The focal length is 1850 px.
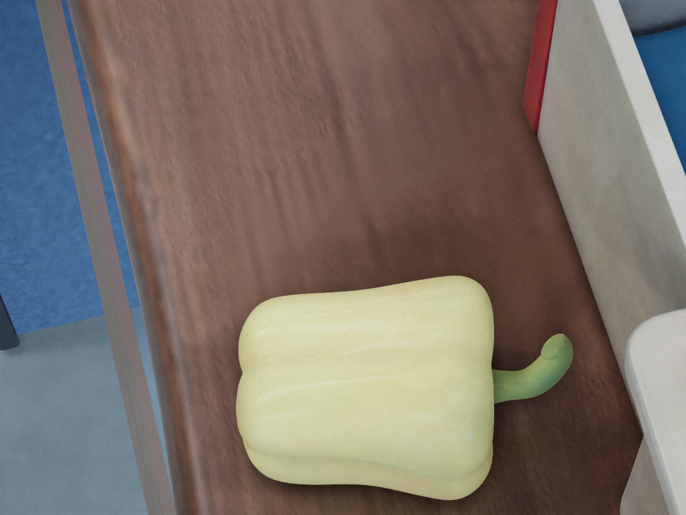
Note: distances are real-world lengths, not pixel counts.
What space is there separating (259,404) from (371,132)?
0.10m

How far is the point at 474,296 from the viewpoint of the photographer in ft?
1.32

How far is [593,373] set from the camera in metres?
0.44

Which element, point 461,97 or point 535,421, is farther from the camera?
point 461,97

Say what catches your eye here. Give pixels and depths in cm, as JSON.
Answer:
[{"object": "yellow bell pepper", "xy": [402, 380], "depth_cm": 39.0}]

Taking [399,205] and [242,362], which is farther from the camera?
[399,205]

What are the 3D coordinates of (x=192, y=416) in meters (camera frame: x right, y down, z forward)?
(-0.035, 0.037, 0.434)

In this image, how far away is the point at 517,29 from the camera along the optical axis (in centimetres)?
47.7

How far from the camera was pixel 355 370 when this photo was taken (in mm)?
394

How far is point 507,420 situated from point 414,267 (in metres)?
0.04

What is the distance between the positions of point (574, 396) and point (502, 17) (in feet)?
0.35

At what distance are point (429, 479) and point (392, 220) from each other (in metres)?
0.08

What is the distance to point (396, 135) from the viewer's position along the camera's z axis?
1.523ft

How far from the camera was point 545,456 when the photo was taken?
0.43 m

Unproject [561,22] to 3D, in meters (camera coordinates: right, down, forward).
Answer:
(0.048, -0.052, 0.409)

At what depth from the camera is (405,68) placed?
473 millimetres

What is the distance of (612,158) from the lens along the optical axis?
1.288ft

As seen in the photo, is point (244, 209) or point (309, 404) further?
point (244, 209)
